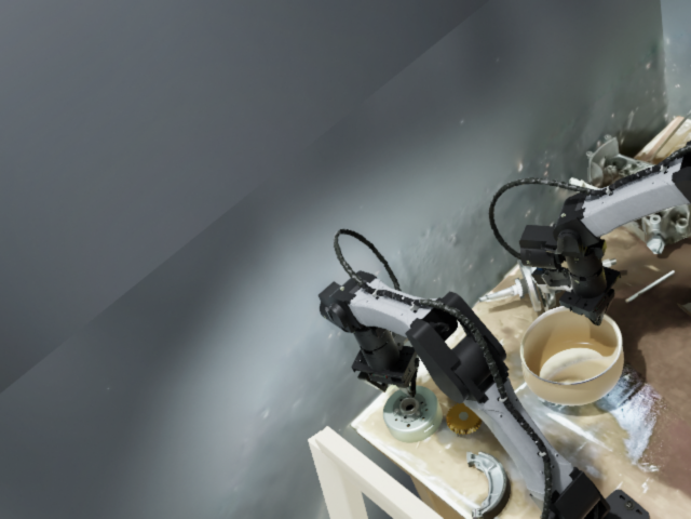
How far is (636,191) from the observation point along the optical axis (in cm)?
131.0

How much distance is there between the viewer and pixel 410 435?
5.271ft

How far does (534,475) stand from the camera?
1266 mm

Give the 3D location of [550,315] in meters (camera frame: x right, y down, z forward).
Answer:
(0.369, 0.100, 1.615)

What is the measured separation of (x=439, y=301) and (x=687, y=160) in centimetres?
41.1

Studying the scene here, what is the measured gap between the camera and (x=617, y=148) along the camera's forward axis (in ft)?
6.215

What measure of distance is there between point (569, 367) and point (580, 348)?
4.7 cm

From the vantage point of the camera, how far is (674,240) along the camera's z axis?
1.730 meters

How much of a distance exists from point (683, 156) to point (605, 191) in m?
0.130

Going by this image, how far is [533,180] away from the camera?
55.29 inches

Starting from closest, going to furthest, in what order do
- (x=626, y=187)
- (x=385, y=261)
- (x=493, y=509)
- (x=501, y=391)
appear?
(x=501, y=391) < (x=626, y=187) < (x=493, y=509) < (x=385, y=261)

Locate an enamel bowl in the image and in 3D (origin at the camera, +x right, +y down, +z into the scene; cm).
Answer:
[565, 372], at (39.5, 20.3, 160.8)

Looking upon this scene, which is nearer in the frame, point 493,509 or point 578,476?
point 578,476

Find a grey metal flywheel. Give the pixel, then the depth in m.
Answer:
(403,406), 1.642 m

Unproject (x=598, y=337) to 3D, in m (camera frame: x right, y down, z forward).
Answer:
(0.461, 0.142, 1.626)

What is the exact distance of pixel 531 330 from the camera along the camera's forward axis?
1605 mm

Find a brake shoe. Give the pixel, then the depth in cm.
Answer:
(499,503), 146.0 cm

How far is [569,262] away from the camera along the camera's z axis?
1.474m

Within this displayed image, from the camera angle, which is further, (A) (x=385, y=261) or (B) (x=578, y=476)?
(A) (x=385, y=261)

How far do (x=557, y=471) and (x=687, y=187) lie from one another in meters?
0.437
